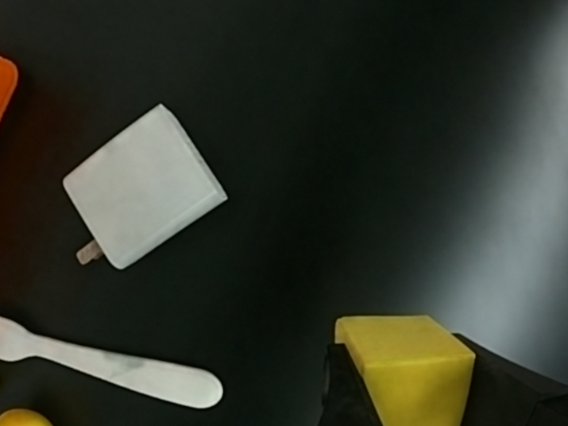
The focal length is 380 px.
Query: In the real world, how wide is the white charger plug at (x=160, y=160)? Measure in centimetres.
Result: 5.3cm
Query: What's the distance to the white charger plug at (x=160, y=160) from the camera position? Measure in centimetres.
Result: 13.2cm
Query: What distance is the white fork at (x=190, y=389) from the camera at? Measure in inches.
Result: 6.7in
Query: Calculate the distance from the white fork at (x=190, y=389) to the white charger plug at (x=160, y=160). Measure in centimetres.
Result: 10.6cm
